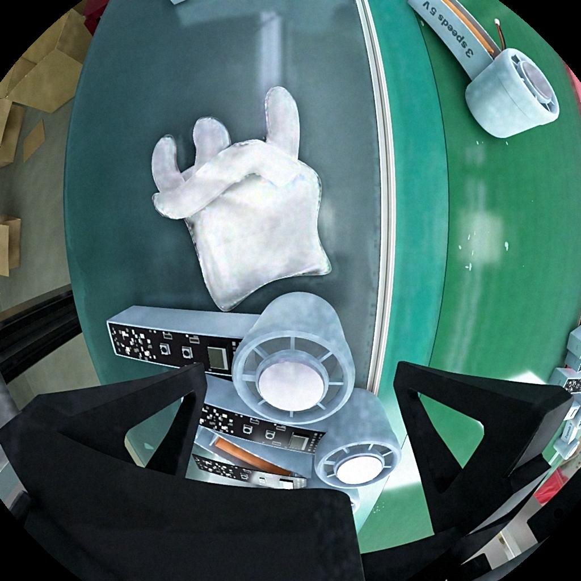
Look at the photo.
which is nearer, the light blue handheld fan seen at (x=290, y=362) or the white cloth glove seen at (x=269, y=194) -> The light blue handheld fan, I think.
Depth to pixel (x=85, y=244), please. Give it in centimetres. -> 14.7 centimeters from the camera.
Which of pixel (x=474, y=440) and pixel (x=310, y=274) is at the greater distance from the camera? -> It's pixel (x=474, y=440).
Find the depth of pixel (x=449, y=219). Give it in centimetres. -> Depth: 14.4 centimeters.
What's the depth of pixel (x=172, y=59) in this frame in centimetres? -> Maybe 11.0 centimeters.
Check whether the distance from the camera to pixel (x=367, y=425) exceeds 6 centimeters. (Y/N) -> Y
What's the range from the camera to pixel (x=317, y=64) in centimetres? -> I'd estimate 11.6 centimeters.
